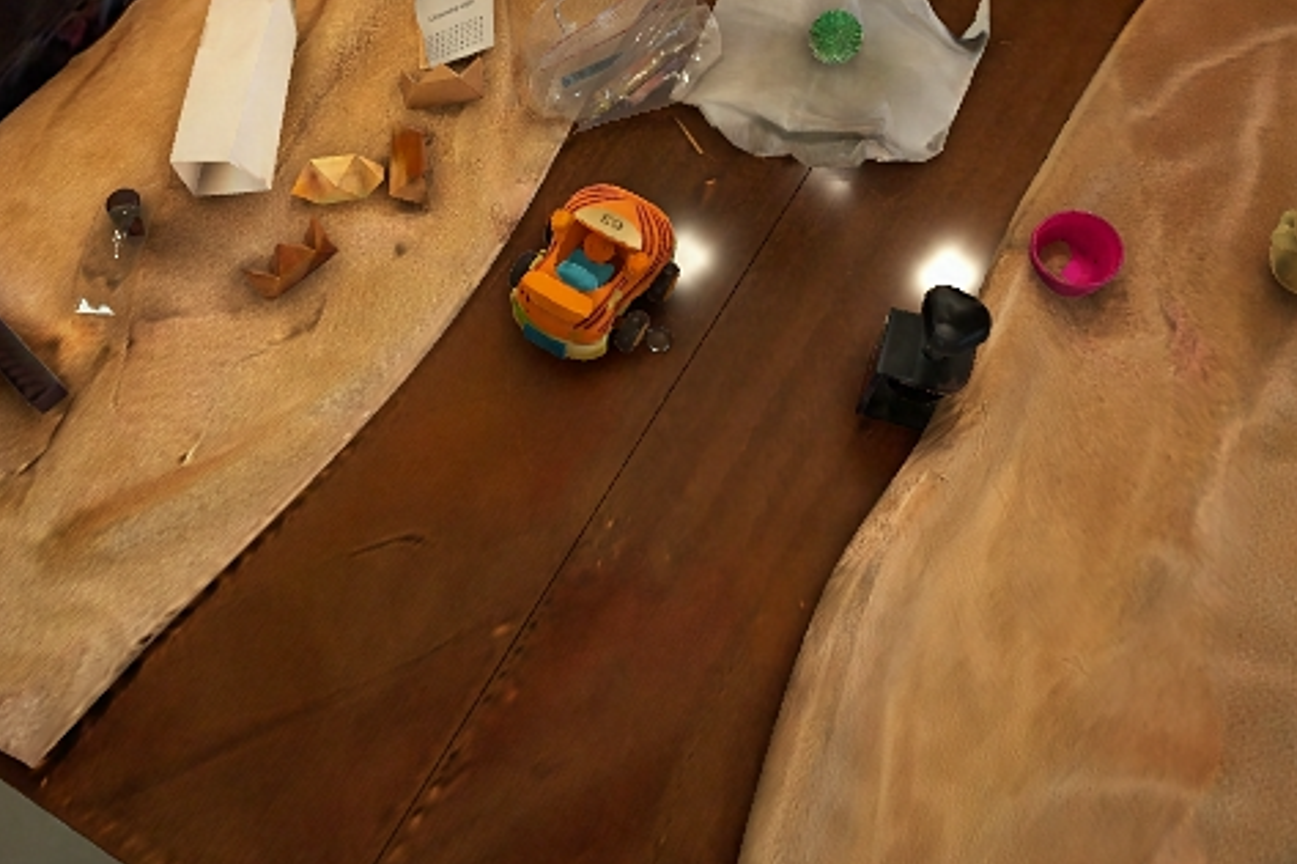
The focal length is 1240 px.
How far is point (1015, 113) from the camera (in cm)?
90.1
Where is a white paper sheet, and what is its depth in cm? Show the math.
Location: (865, 102)
Endpoints: (718, 35), (967, 89)
Size in pixels = √((967 - 718)² + (89 - 35)²) = 255 px
Actual size ≈ 18.6 cm
Distance from the camera = focal length · actual size / size in pixels = 1240 · 18.6 / 255 = 90.4 cm
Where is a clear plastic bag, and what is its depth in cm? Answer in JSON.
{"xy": [588, 34], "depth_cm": 83.9}
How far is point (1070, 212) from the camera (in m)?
0.828
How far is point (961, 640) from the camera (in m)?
0.753
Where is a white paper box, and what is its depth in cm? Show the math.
Location: (228, 75)
Endpoints: (190, 76), (287, 92)
Size in pixels = √((287 - 190)² + (92 - 76)²) = 98 px
Actual size ≈ 6.5 cm
Distance from the camera = focal length · actual size / size in pixels = 1240 · 6.5 / 98 = 82.2 cm
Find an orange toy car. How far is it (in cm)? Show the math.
Location: (560, 308)
Endpoints: (546, 350), (643, 200)
Size in pixels = √((643 - 546)² + (350 - 200)²) = 179 px
Actual size ≈ 11.9 cm
Distance from the camera = focal length · actual size / size in pixels = 1240 · 11.9 / 179 = 82.4 cm
